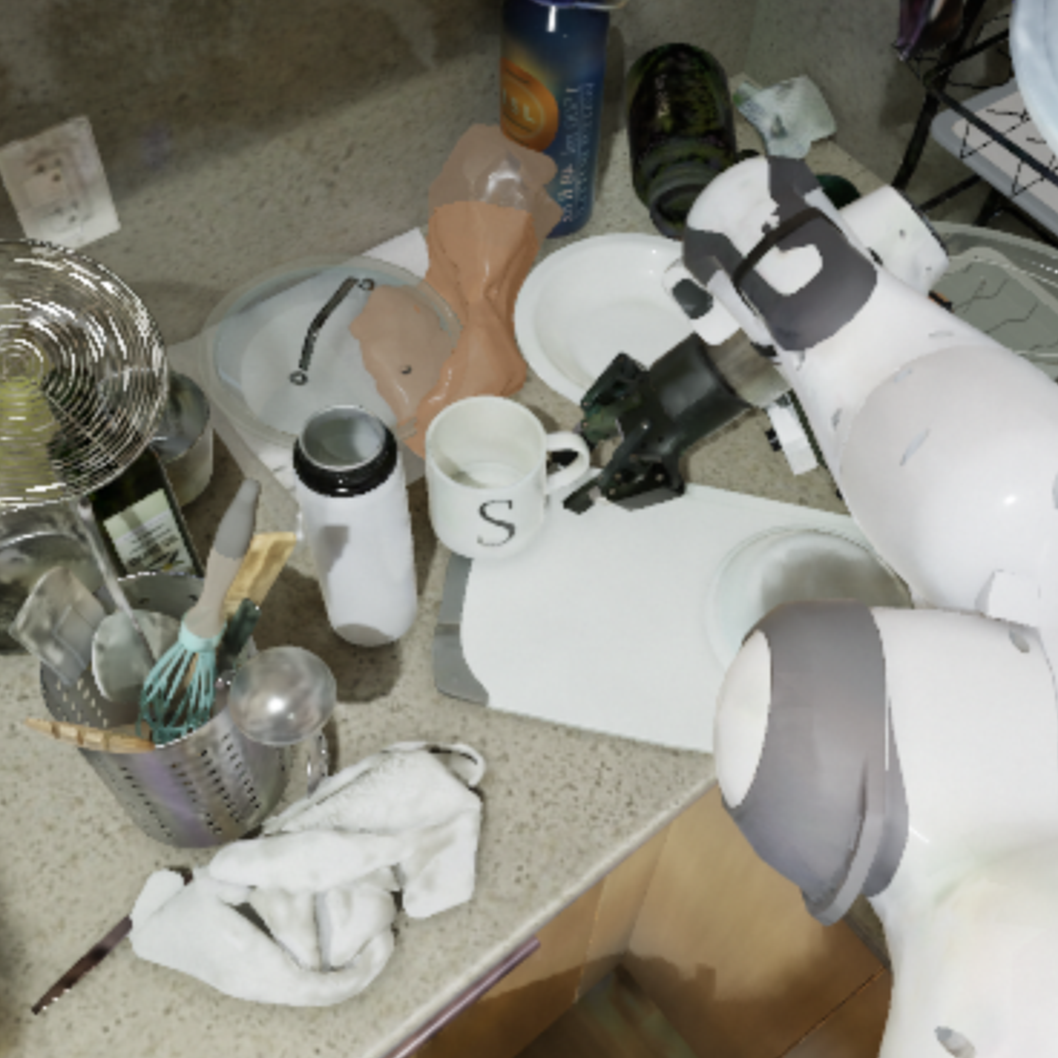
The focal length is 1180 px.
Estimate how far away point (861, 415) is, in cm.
53.7
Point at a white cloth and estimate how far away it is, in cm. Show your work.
Position in the image: (337, 884)
Endpoints: (283, 810), (375, 977)
Size in the image = sqrt((375 - 283)**2 + (977 - 810)**2) = 191 px
True size ~ 12.8 cm
Distance from the camera = focal length * true size / size in the image = 1180 * 12.8 / 191 = 79.1 cm
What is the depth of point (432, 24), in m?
1.01
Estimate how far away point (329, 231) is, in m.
1.10
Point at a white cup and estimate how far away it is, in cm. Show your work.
Position in the image: (484, 464)
Endpoints: (453, 551), (528, 408)
Size in the image = sqrt((528 - 453)**2 + (551 - 408)**2) = 161 px
True size ~ 13.3 cm
Distance from the camera = focal length * true size / size in the image = 1180 * 13.3 / 161 = 97.5 cm
